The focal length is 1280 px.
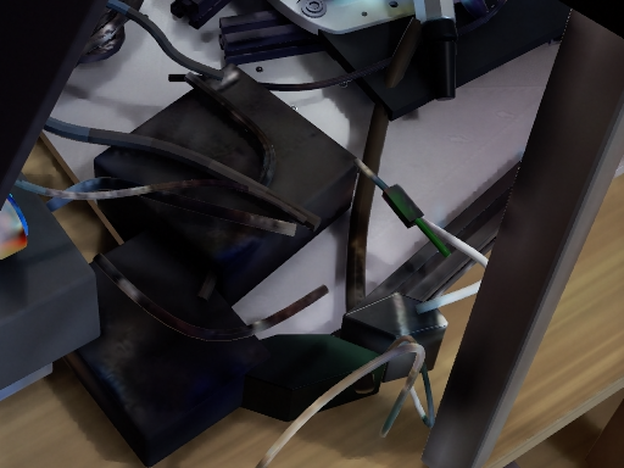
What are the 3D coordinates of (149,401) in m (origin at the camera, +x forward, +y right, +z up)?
(0.679, -0.086, -0.089)

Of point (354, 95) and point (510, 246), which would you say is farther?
point (354, 95)

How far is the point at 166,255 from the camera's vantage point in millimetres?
731

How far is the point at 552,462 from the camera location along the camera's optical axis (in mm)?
1534

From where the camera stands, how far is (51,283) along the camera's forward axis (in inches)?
25.16

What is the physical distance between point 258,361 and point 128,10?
0.718 ft

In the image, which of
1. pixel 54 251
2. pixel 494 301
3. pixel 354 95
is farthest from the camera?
pixel 354 95

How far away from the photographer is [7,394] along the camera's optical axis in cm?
70.9

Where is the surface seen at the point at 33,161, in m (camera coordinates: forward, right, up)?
(0.812, -0.176, 0.046)

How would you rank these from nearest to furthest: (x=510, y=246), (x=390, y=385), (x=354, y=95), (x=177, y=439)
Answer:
1. (x=510, y=246)
2. (x=177, y=439)
3. (x=390, y=385)
4. (x=354, y=95)

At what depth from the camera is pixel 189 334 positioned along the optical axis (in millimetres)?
664

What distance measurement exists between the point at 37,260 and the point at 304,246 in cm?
18.9

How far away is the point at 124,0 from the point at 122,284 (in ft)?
0.83

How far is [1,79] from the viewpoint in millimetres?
554

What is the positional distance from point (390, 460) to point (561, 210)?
0.871 ft

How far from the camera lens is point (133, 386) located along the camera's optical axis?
0.68m

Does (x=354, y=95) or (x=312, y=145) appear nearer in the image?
(x=312, y=145)

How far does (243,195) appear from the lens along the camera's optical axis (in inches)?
28.84

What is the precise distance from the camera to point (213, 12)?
0.87 meters

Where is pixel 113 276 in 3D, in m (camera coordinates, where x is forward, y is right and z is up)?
(0.671, -0.104, -0.022)

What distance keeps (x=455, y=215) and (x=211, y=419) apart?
20.7 centimetres

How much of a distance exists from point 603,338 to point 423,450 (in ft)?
0.45

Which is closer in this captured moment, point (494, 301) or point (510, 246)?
point (510, 246)
